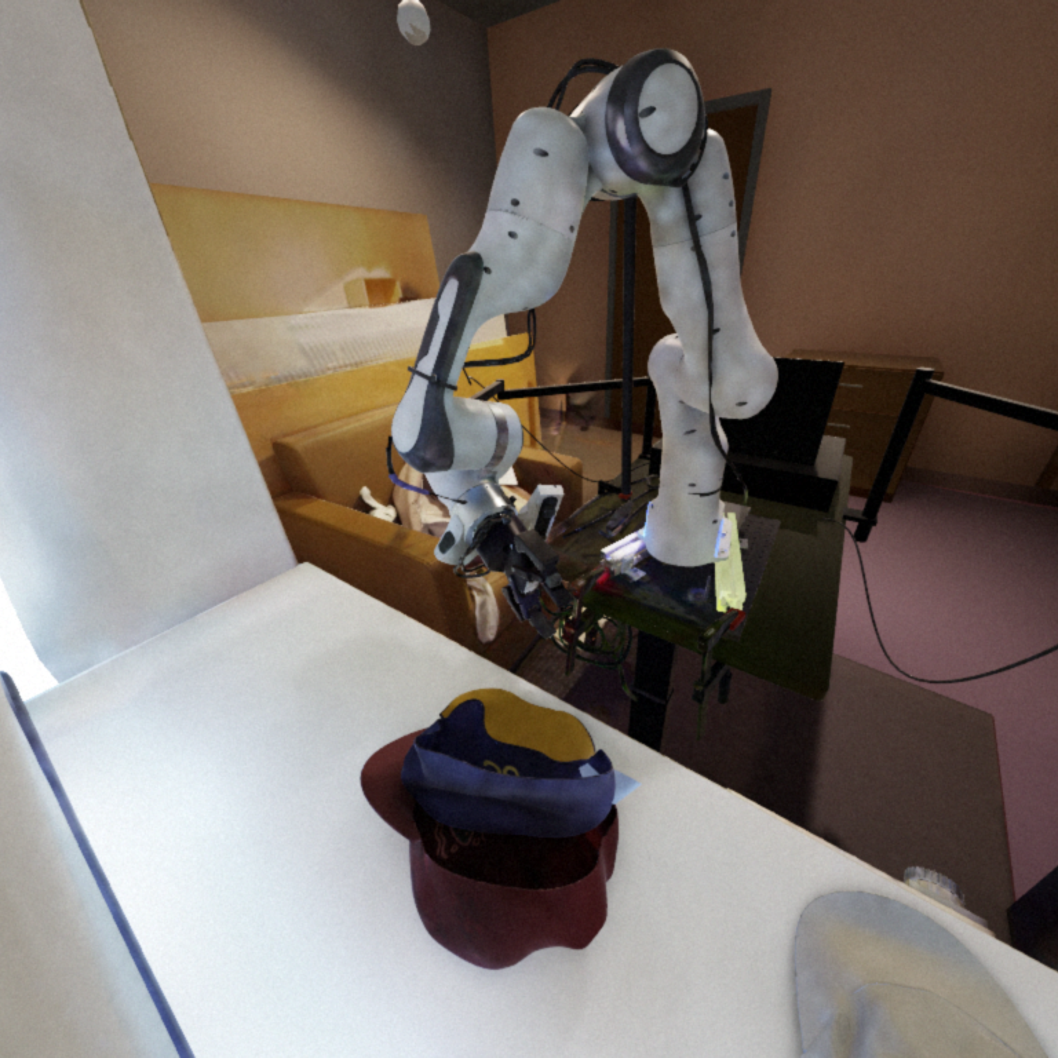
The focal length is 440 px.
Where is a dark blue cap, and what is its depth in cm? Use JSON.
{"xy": [524, 745], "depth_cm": 50.3}
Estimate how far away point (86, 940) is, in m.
0.223
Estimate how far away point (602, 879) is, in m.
0.364
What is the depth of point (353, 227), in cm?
166.4
